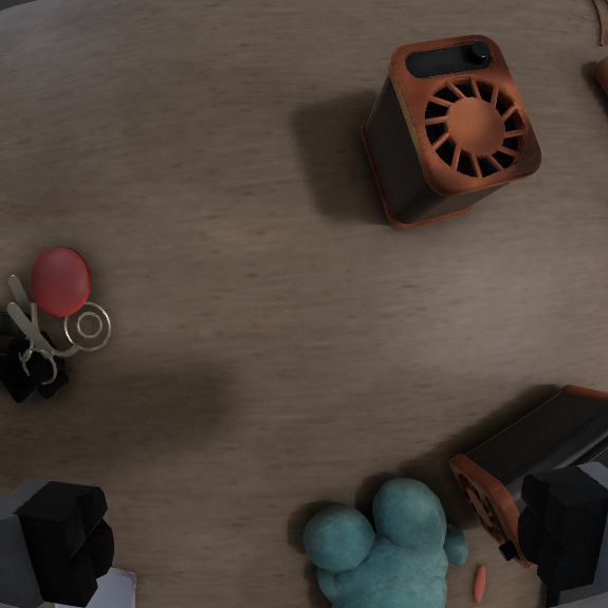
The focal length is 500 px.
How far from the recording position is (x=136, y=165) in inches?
11.29

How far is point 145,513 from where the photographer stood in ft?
0.923

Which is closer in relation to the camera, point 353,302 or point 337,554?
point 337,554

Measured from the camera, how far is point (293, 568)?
0.284m

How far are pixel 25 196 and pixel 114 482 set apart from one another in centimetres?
18.7

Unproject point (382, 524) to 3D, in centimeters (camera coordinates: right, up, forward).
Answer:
(4.2, -12.4, 26.0)

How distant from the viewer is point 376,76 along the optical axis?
0.295m

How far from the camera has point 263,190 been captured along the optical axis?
29.0 cm

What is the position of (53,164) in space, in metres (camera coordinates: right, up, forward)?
(-0.161, 0.086, 0.285)

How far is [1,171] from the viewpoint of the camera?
28.3cm

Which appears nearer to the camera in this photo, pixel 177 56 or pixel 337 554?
pixel 337 554

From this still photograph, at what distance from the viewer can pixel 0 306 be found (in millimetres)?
281

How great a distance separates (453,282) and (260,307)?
0.380ft

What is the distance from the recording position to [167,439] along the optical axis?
0.283 m

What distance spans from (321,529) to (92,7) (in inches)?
14.44

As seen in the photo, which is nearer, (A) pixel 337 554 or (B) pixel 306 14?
(A) pixel 337 554

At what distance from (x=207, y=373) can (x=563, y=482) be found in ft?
0.767
